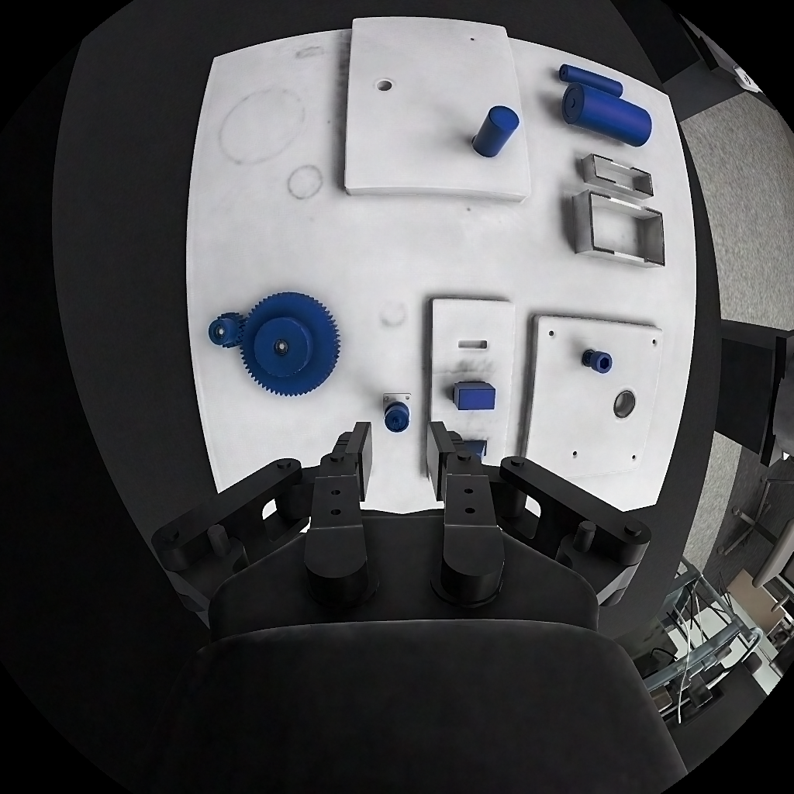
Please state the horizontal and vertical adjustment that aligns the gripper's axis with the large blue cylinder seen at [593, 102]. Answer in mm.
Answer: It's 120 millimeters right and 206 millimeters up.
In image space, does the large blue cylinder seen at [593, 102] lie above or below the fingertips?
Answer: In the shot, the large blue cylinder seen at [593, 102] is above the fingertips.
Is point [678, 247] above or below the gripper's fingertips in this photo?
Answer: Point [678, 247] appears above the gripper's fingertips in the photo.
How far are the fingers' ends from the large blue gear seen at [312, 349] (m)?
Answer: My estimate: 0.076 meters.
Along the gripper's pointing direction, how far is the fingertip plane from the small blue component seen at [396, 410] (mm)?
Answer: Roughly 27 millimeters ahead of the tips.
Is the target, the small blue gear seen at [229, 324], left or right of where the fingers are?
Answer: The answer is left.
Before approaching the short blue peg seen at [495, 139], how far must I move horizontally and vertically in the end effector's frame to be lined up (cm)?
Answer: You'd move 4.9 centimeters right and 15.5 centimeters up.
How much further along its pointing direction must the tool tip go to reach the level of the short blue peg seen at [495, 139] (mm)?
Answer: Around 17 millimeters forward.
